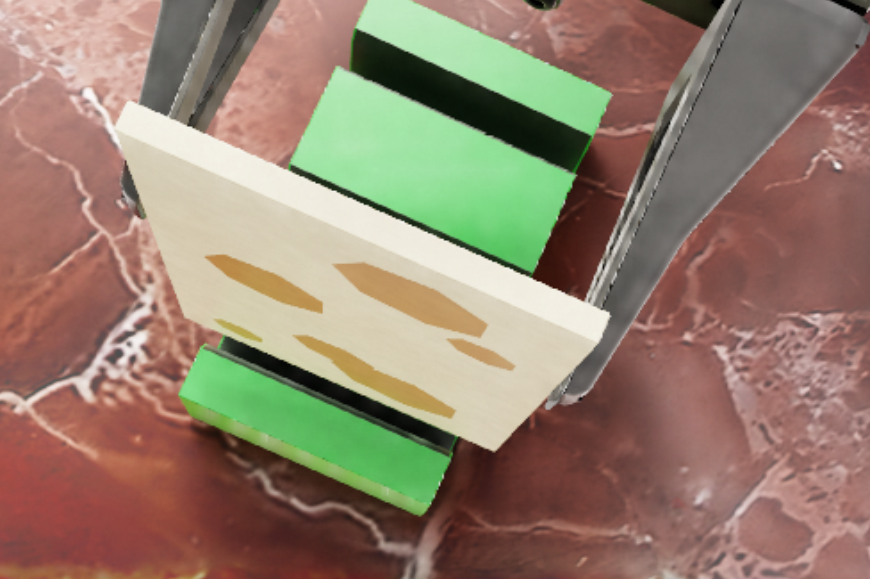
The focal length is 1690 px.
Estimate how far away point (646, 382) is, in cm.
44.5
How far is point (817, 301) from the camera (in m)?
0.456
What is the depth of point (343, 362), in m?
0.350
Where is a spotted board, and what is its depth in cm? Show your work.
Location: (323, 253)
Edges: (140, 201), (557, 386)
Apparent size = √((557 - 140)² + (386 - 201)²) = 456 px
Real size ≈ 7.6 cm
Distance = focal length × real size / apparent size = 1690 × 7.6 / 456 = 28.2 cm
